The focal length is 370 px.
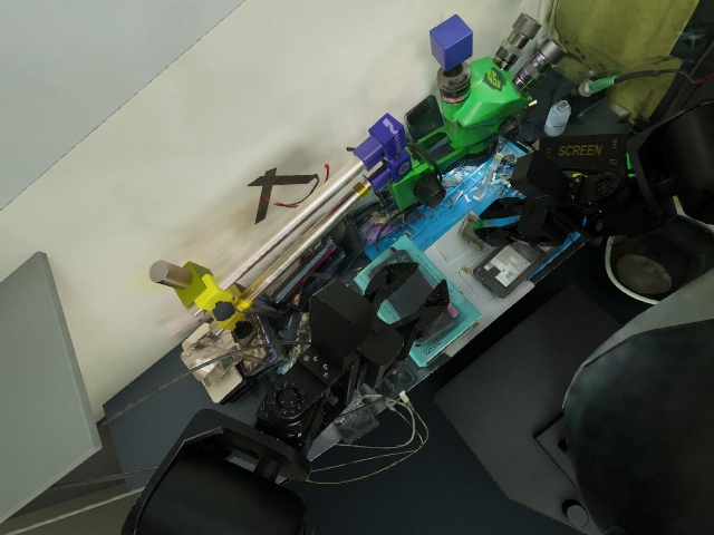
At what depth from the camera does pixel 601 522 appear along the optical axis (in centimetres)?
22.5

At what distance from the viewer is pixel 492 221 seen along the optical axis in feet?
2.48

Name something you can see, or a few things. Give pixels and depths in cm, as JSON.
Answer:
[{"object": "green microscope", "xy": [478, 105], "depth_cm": 56.4}]

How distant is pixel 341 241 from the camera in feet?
2.72

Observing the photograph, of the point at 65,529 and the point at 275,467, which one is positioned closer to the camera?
the point at 275,467

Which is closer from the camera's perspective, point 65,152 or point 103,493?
point 65,152

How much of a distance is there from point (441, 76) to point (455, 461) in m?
1.30

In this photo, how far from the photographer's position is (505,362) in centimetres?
113.1

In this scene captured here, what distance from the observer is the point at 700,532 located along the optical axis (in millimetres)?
145

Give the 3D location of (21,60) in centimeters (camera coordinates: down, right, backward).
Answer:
(-19.1, -30.9, -34.0)

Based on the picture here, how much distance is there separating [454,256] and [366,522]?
1.16m

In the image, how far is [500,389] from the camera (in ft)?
3.66

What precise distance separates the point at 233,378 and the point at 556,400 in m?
0.90

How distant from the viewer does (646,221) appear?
1.484 ft

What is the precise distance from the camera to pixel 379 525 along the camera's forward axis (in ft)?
4.46

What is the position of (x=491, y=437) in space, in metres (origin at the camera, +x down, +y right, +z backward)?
(0.501, 0.396, -1.088)

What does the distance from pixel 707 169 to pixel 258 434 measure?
0.50 metres

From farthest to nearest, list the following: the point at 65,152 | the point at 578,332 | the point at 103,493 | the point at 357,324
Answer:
1. the point at 103,493
2. the point at 578,332
3. the point at 65,152
4. the point at 357,324
